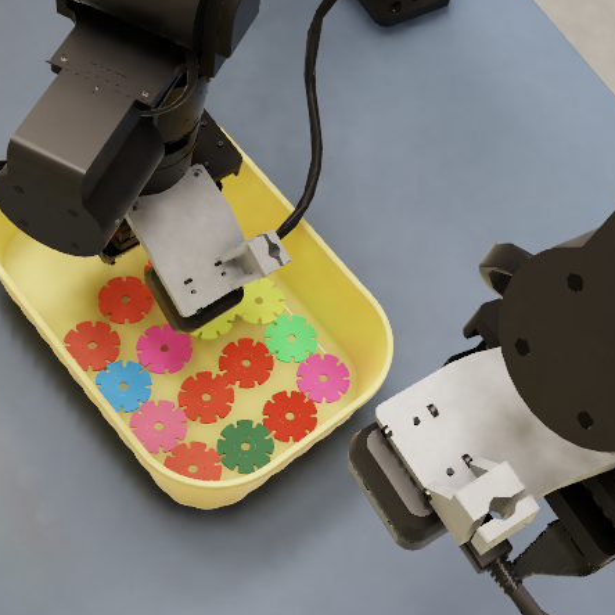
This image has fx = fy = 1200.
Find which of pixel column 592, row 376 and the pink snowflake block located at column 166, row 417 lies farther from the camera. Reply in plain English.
My answer is the pink snowflake block located at column 166, row 417.
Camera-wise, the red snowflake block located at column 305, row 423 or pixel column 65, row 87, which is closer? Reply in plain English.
Pixel column 65, row 87 is closer to the camera.
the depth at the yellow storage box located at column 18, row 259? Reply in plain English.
The camera is 76.4 centimeters from the yellow storage box located at column 18, row 259.
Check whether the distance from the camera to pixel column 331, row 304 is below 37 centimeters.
no
